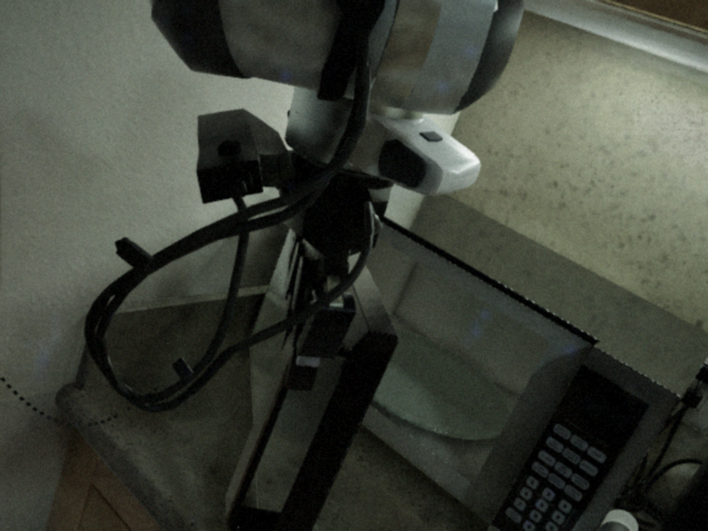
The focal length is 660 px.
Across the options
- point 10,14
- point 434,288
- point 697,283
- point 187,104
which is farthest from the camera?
point 434,288

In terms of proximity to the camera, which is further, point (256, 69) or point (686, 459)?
point (686, 459)

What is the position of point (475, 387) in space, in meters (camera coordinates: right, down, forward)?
(0.181, 0.182, 0.983)

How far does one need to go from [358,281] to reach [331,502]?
0.973ft

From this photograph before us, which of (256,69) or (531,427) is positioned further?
(531,427)

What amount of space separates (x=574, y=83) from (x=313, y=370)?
27.55 inches

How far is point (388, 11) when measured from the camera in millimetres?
289

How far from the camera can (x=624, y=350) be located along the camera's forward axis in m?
0.671

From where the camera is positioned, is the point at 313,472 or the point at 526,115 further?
the point at 526,115

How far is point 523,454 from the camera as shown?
72.3 centimetres

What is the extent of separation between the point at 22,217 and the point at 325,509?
0.426 meters

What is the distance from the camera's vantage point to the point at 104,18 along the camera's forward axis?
56.7cm

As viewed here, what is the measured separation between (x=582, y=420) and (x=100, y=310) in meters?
0.501

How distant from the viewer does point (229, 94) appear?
0.712 metres

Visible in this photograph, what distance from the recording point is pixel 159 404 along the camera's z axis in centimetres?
34.8

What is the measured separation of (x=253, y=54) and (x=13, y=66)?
328 mm

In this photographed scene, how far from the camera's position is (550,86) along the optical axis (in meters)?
1.006

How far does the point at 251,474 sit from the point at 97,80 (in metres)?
0.371

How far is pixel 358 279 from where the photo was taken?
570 millimetres

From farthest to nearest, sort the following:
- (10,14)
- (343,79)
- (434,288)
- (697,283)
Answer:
(434,288), (697,283), (10,14), (343,79)

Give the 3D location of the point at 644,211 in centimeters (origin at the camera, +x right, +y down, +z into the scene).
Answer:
(41.4, -7.6, 93.9)

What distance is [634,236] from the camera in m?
0.949

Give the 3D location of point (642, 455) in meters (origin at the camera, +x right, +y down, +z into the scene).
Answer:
(0.274, 0.180, 0.626)
